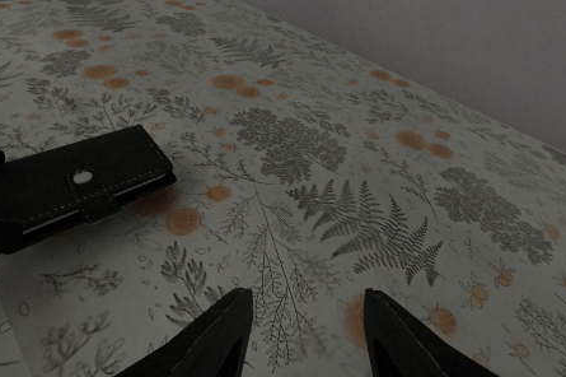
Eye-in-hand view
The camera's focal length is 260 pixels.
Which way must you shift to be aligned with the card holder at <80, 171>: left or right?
left
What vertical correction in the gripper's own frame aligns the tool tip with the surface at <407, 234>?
down 0.062 m
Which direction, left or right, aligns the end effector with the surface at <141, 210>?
left
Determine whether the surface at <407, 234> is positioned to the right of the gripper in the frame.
yes
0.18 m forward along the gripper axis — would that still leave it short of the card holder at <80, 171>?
no
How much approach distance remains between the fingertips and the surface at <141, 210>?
0.142 m
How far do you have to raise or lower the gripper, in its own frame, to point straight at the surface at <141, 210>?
down 0.031 m
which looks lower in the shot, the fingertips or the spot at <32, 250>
the fingertips
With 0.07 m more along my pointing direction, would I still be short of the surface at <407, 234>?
yes
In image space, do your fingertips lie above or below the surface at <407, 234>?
below
